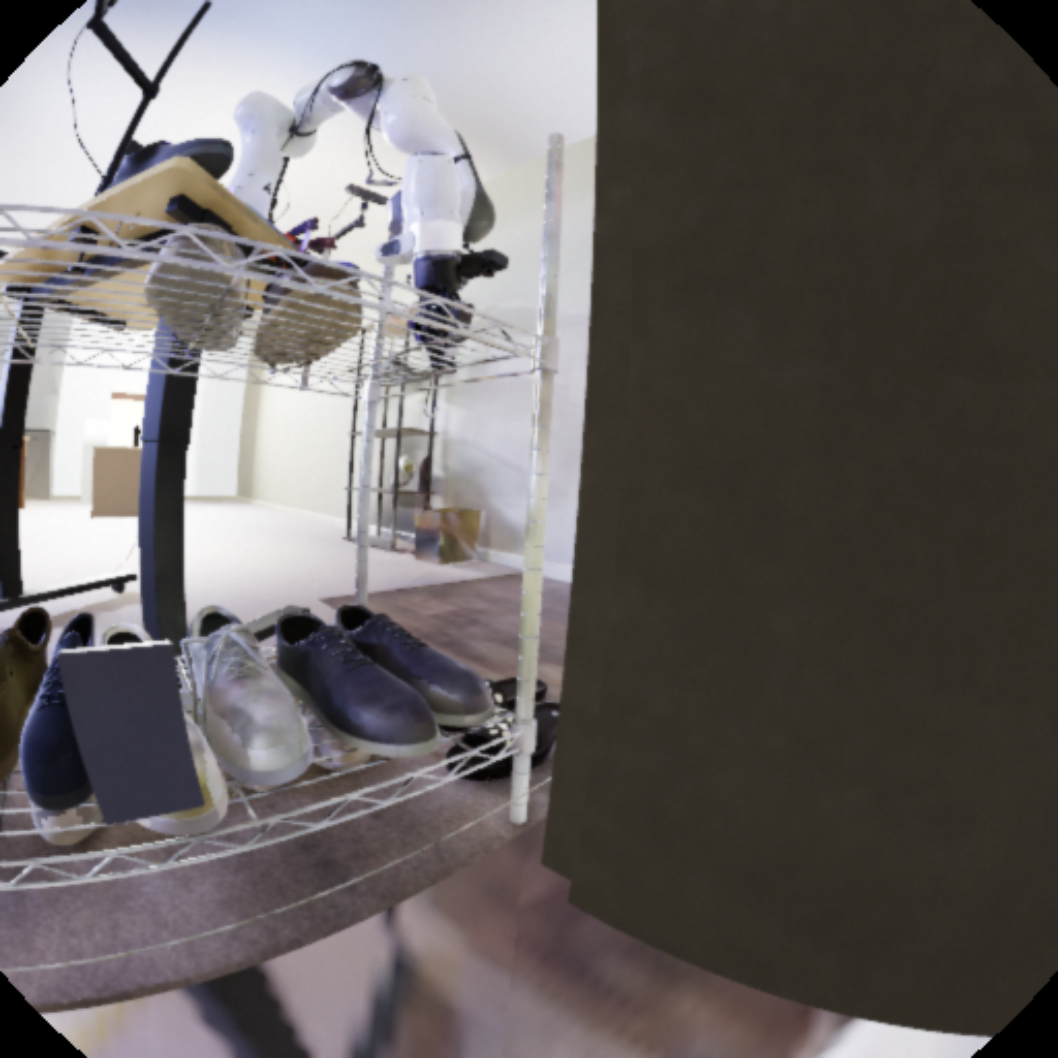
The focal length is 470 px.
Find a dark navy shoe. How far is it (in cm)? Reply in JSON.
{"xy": [337, 685], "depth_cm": 45.5}
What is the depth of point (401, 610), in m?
1.516
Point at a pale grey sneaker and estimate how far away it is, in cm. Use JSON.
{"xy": [255, 738], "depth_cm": 33.1}
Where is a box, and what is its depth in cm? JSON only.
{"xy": [461, 530], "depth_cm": 248.7}
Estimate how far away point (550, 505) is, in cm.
230.2
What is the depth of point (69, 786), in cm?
20.3
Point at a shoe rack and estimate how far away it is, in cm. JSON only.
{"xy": [536, 503], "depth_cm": 49.7}
